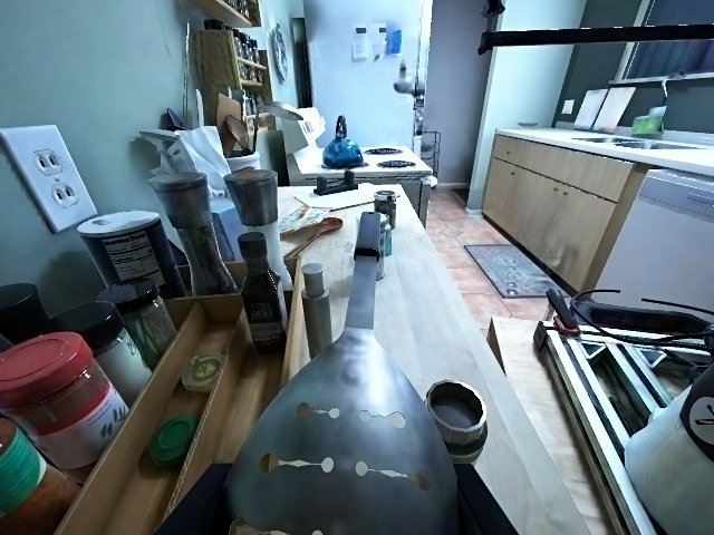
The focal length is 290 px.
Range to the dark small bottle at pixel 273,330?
approx. 33.4 centimeters
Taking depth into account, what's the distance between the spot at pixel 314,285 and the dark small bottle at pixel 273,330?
approx. 12.1 centimeters
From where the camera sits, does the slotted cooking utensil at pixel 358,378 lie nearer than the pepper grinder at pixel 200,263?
yes
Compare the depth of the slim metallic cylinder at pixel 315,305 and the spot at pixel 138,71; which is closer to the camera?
the slim metallic cylinder at pixel 315,305
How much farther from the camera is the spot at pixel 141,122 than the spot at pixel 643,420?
approx. 13.7 centimeters
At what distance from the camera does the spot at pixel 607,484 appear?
approx. 31.1 centimeters
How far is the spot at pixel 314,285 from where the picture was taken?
approx. 24.5 centimeters
